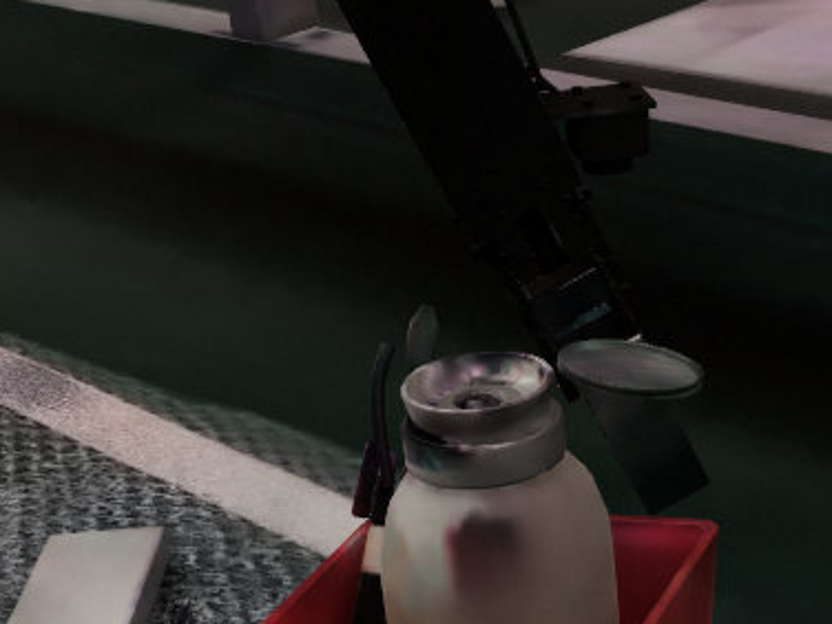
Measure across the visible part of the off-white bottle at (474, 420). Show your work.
Real span: about 4.1 cm
Edge pixels: (401, 430), (561, 410)
Span in pixels = sqrt((561 - 401)^2 + (430 - 410)^2) = 161 px
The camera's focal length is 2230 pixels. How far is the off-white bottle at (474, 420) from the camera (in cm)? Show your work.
Depth = focal length * real span / span in pixels = 2230 * 4.1 / 161 = 56.8 cm
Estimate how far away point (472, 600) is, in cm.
56.8
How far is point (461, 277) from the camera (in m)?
1.07
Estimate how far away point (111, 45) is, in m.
1.56
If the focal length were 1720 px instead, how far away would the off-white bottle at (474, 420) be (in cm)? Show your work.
Depth = focal length * real span / span in pixels = 1720 * 4.1 / 161 = 43.8 cm
